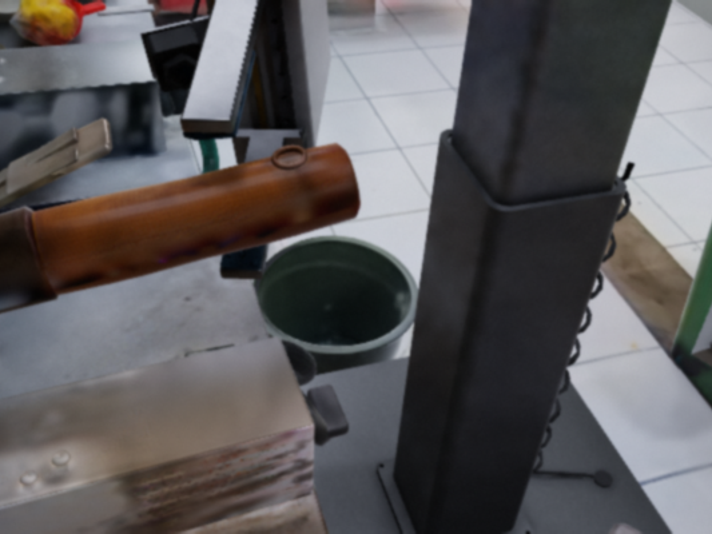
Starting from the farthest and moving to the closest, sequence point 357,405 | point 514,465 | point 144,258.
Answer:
point 357,405
point 514,465
point 144,258

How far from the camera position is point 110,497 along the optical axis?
0.41 m

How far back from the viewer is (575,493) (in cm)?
116.1

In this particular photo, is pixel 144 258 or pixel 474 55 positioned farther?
pixel 474 55

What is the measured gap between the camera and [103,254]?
297mm

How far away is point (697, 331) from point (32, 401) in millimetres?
1503

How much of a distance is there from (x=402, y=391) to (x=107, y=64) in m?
0.76

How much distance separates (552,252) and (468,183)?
0.342 ft

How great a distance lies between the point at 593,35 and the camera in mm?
611

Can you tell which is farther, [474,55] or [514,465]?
[514,465]

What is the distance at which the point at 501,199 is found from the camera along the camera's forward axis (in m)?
0.70

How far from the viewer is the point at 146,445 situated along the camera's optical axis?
41.7cm

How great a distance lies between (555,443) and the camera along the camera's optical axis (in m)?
1.23

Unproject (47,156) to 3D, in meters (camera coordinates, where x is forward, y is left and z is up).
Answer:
(0.271, 0.105, 0.038)

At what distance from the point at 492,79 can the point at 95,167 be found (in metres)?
0.36

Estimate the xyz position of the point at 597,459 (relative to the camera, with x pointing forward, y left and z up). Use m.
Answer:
(1.208, -0.369, -0.295)

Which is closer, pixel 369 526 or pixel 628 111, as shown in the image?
pixel 628 111

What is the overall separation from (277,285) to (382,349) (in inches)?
10.43

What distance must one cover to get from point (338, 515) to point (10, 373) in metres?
0.68

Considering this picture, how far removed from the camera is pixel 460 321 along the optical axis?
0.81 metres

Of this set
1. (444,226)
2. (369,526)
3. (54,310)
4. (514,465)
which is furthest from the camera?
(369,526)

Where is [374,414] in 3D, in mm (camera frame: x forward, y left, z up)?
(1254, -30, -233)

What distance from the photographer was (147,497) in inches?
16.59
